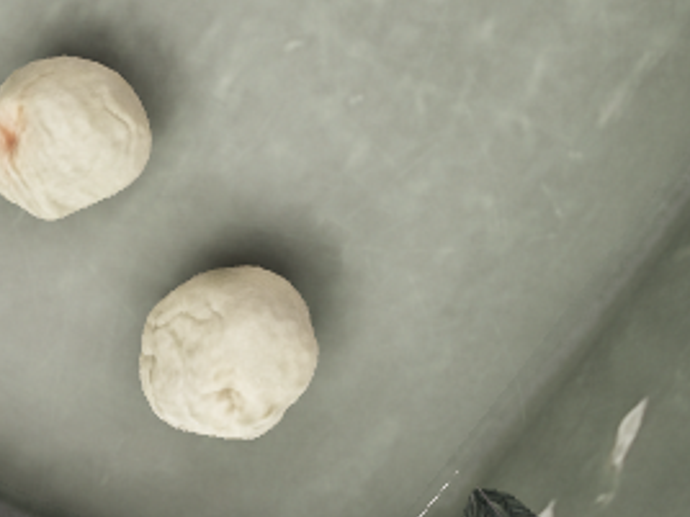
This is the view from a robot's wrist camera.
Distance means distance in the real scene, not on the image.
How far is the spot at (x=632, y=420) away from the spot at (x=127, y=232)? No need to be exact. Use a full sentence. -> As the crow flies, the spot at (x=632, y=420) to the spot at (x=127, y=232) is 0.10 metres.
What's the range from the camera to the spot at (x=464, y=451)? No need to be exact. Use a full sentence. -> The photo places the spot at (x=464, y=451) at a depth of 0.28 metres.
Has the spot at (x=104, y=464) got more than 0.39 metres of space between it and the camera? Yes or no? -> no
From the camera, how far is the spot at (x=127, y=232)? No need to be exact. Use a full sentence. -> The camera is separated from the spot at (x=127, y=232) by 0.27 metres.
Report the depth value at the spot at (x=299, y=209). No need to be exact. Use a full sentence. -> The camera depth at the spot at (x=299, y=209) is 0.27 metres.
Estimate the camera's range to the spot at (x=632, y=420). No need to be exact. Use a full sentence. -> The distance between the camera and the spot at (x=632, y=420) comes out to 0.25 metres.
